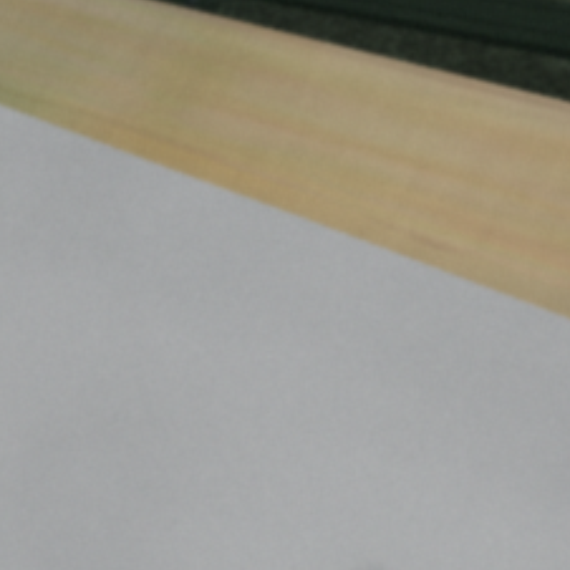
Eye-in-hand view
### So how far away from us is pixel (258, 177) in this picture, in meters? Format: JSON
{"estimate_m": 0.345}

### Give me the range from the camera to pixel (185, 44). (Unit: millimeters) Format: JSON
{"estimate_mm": 398}

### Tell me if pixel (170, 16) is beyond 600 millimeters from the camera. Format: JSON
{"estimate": false}

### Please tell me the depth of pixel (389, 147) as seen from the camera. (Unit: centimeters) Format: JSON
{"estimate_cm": 33.1}

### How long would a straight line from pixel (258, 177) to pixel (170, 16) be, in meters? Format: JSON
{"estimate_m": 0.127}

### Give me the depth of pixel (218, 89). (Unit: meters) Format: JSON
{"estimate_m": 0.377}

